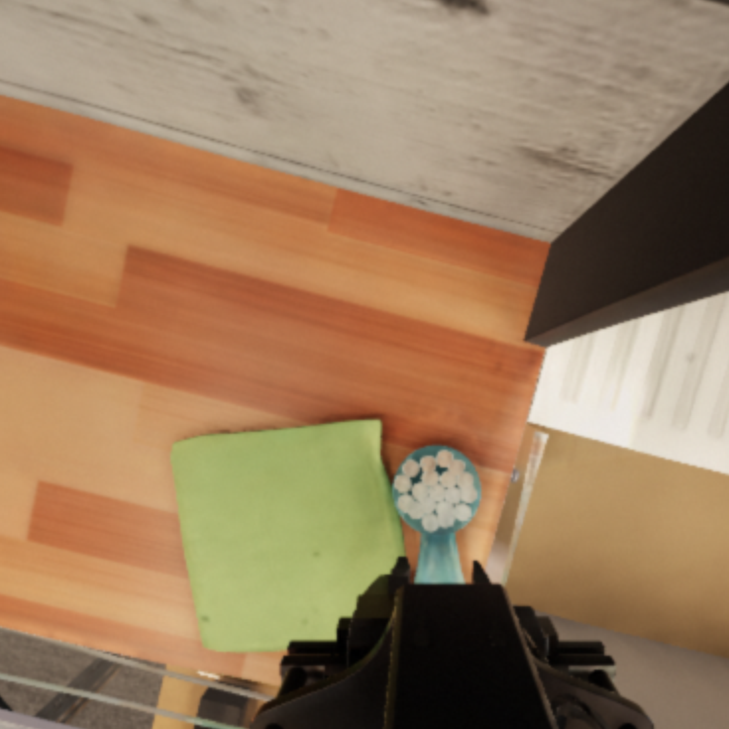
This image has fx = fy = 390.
How far is the light blue brush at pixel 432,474 beyond where the jaws currently end, along the gripper axis? Measure in millimeters. Number only.
Answer:
8
How far is pixel 220,365 beyond where the jaws currently end, along the gripper axis? Measure in millimeters. Number only.
Answer:
30
In order to align with pixel 220,365, should the arm translate left or right?
Answer:
left
image from the wrist: is it up or down to get on the light blue brush
Answer:
up
wrist cam: pixel 220,365 above or below the jaws' center line, how far
Measure in millimeters. Number only. Positive means down.
Answer:
-88
Lateral offset, tool tip to the light blue brush? Measure in millimeters. Number only. Positive means right.
Answer:
-2
